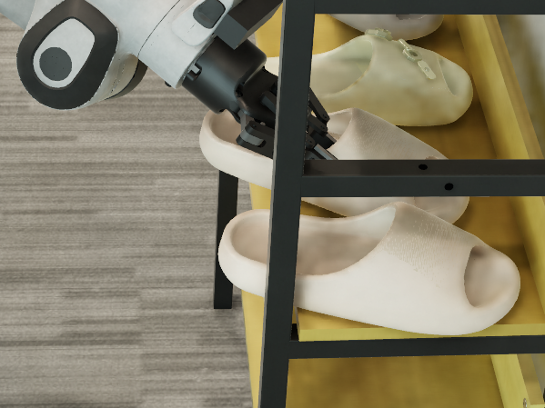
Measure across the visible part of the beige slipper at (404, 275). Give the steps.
Actual size ≈ 11.4 cm
Edges: (394, 328), (419, 208)
Size in pixels = √((419 − 394)² + (328 − 208)²) = 123 px
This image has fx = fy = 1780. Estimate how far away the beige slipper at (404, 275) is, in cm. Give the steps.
Depth = focal length × actual size / size in pixels = 1780 × 11.4 / 123 = 165.0 cm
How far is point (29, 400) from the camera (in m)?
2.18
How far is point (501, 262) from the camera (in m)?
1.66
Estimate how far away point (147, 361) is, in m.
2.25
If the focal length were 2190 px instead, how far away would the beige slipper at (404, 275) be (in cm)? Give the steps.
Depth = focal length × actual size / size in pixels = 2190 × 11.4 / 123 = 203.0 cm
